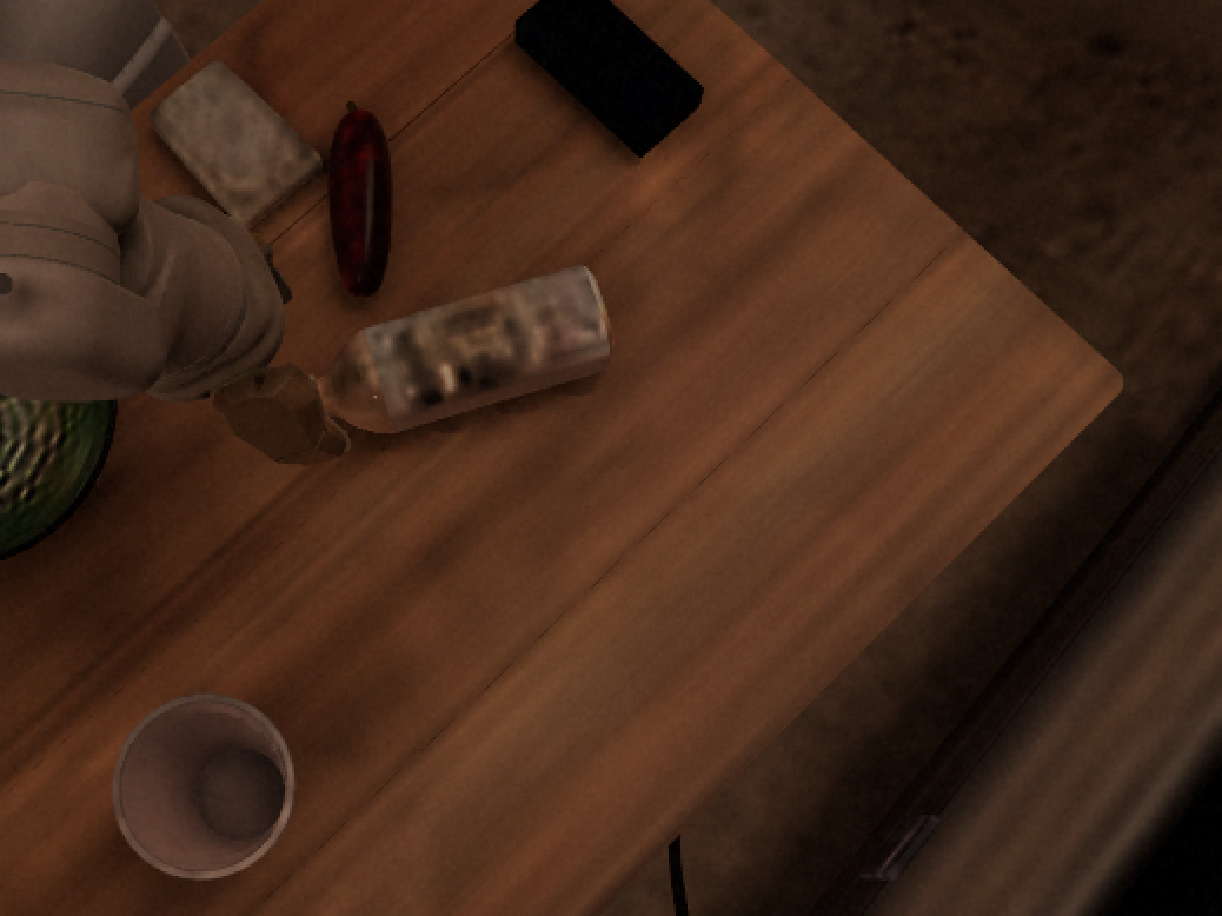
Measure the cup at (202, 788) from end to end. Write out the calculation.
Actual size ≈ 9.8 cm
Edge pixels: (161, 871), (246, 702)
Apparent size = √((246 − 161)² + (871 − 702)²) = 189 px
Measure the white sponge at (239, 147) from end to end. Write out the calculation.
Actual size ≈ 10.8 cm
Edge pixels: (183, 85), (287, 200)
Apparent size = √((287 − 183)² + (200 − 85)²) = 155 px
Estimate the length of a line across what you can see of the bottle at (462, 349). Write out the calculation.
Actual size ≈ 6.9 cm
Edge pixels: (449, 304), (479, 406)
Apparent size = √((479 − 449)² + (406 − 304)²) = 106 px
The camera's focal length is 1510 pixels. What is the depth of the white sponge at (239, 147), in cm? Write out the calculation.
Depth = focal length × actual size ÷ apparent size = 1510 × 10.8 ÷ 155 = 105.2 cm
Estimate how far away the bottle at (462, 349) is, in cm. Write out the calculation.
Depth = focal length × actual size ÷ apparent size = 1510 × 6.9 ÷ 106 = 98.3 cm
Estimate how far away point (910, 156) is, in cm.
150.9
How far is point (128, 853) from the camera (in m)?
0.92
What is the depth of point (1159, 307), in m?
1.46
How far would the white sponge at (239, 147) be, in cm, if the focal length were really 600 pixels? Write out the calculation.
Depth = focal length × actual size ÷ apparent size = 600 × 10.8 ÷ 155 = 41.8 cm
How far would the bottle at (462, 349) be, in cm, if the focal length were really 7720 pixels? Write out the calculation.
Depth = focal length × actual size ÷ apparent size = 7720 × 6.9 ÷ 106 = 502.5 cm
